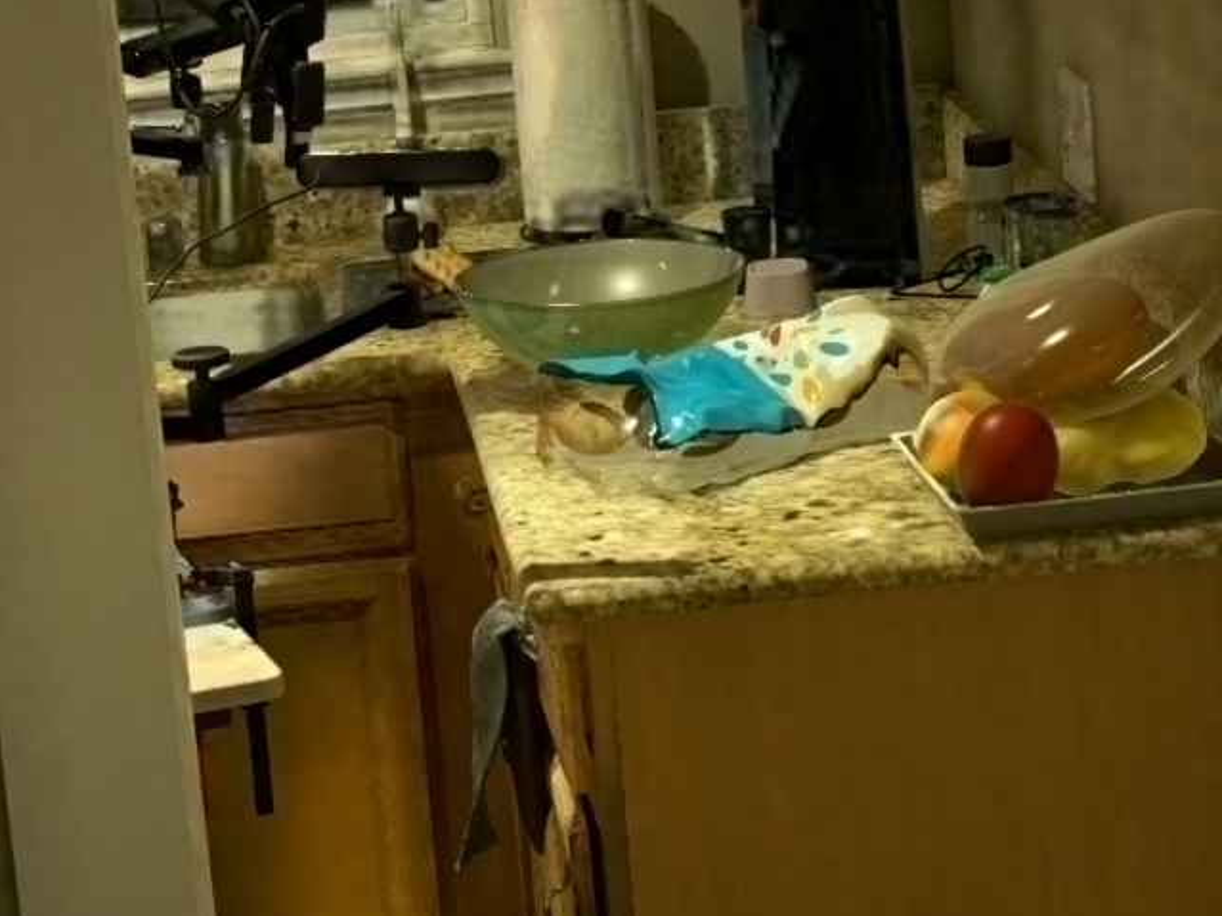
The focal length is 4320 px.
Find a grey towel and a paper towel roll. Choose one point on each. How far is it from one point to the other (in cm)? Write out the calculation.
Grey towel: at (492, 681), depth ~ 389.7 cm
Paper towel roll: at (603, 155), depth ~ 491.2 cm
Gap in the image plane ~ 53.1 cm
Depth gap = 491.2 - 389.7 = 101.5 cm
Total distance = sqrt(gap in the image plane**2 + depth gap**2) = sqrt(53.1**2 + 101.5**2) = 114.6 cm
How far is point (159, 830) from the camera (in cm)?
214.9
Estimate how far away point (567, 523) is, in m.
3.806
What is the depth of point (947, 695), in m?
3.687
